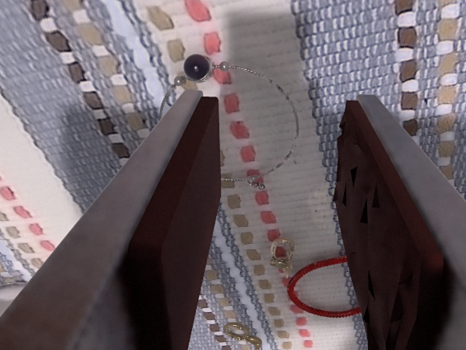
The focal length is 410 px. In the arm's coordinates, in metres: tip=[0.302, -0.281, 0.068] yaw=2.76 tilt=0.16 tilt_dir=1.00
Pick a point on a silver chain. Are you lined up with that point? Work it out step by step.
Silver chain: at (198, 70)
Spot straight below the gripper: (284, 17)
Gap right in the image ~ -0.030 m
Gap up in the image ~ -0.016 m
Image right, in the arm's axes = (cos(yaw), sin(yaw)) = (cos(2.76), sin(2.76)) = (-0.928, 0.372)
Image up, in the arm's axes = (-sin(yaw), cos(yaw)) = (-0.372, -0.928)
Move = gap right * image right + gap up * image up = -0.030 * (-0.928, 0.372) + (-0.016) * (-0.372, -0.928) = (0.034, 0.004) m
New position = tip + move = (0.302, -0.281) + (0.034, 0.004) = (0.336, -0.277) m
Distance to move = sqrt(0.034**2 + 0.004**2) = 0.034 m
Lined up (within 0.02 m)? 0.034 >= 0.02, so no
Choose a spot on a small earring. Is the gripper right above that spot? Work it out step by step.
Small earring: at (284, 261)
Spot straight below the gripper: (284, 17)
Gap right in the image ~ 0.007 m
Gap up in the image ~ -0.128 m
Image right, in the arm's axes = (cos(yaw), sin(yaw)) = (cos(2.76), sin(2.76)) = (-0.928, 0.372)
Image up, in the arm's axes = (-sin(yaw), cos(yaw)) = (-0.372, -0.928)
Move = gap right * image right + gap up * image up = 0.007 * (-0.928, 0.372) + (-0.128) * (-0.372, -0.928) = (0.041, 0.121) m
New position = tip + move = (0.302, -0.281) + (0.041, 0.121) = (0.343, -0.160) m
Distance to move = sqrt(0.041**2 + 0.121**2) = 0.128 m
Lined up (within 0.02 m)? 0.128 >= 0.02, so no
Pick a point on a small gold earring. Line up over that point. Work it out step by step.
Small gold earring: at (251, 339)
Spot straight below the gripper: (284, 17)
Gap right in the image ~ -0.010 m
Gap up in the image ~ -0.207 m
Image right, in the arm's axes = (cos(yaw), sin(yaw)) = (cos(2.76), sin(2.76)) = (-0.928, 0.372)
Image up, in the arm's axes = (-sin(yaw), cos(yaw)) = (-0.372, -0.928)
Move = gap right * image right + gap up * image up = -0.010 * (-0.928, 0.372) + (-0.207) * (-0.372, -0.928) = (0.086, 0.188) m
New position = tip + move = (0.302, -0.281) + (0.086, 0.188) = (0.388, -0.093) m
Distance to move = sqrt(0.086**2 + 0.188**2) = 0.207 m
Lined up before moving (within 0.02 m)? 0.207 >= 0.02, so no
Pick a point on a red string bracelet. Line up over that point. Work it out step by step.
Red string bracelet: at (294, 280)
Spot straight below the gripper: (284, 17)
Gap right in the image ~ 0.014 m
Gap up in the image ~ -0.141 m
Image right, in the arm's axes = (cos(yaw), sin(yaw)) = (cos(2.76), sin(2.76)) = (-0.928, 0.372)
Image up, in the arm's axes = (-sin(yaw), cos(yaw)) = (-0.372, -0.928)
Move = gap right * image right + gap up * image up = 0.014 * (-0.928, 0.372) + (-0.141) * (-0.372, -0.928) = (0.039, 0.136) m
New position = tip + move = (0.302, -0.281) + (0.039, 0.136) = (0.341, -0.145) m
Distance to move = sqrt(0.039**2 + 0.136**2) = 0.141 m
Lined up before moving (within 0.02 m)? 0.141 >= 0.02, so no
